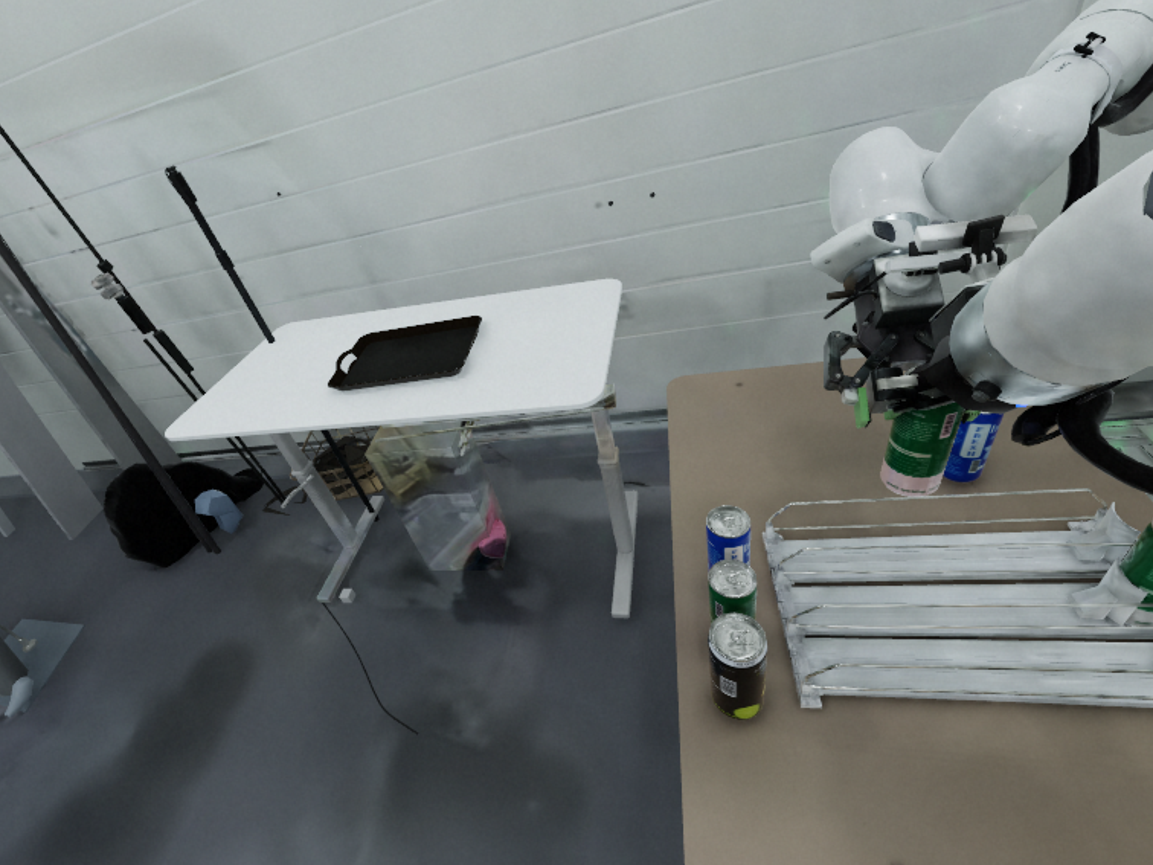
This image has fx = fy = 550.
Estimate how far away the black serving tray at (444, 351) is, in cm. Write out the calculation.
True size ~ 39.0 cm
Edge pixels: (335, 366), (472, 344)
Size in the image = sqrt((472 - 335)**2 + (366 - 344)**2) = 139 px
Depth = focal length * true size / size in the image = 550 * 39.0 / 139 = 154.3 cm
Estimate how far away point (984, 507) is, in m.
0.75
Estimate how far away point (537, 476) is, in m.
2.37
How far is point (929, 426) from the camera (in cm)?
50.6
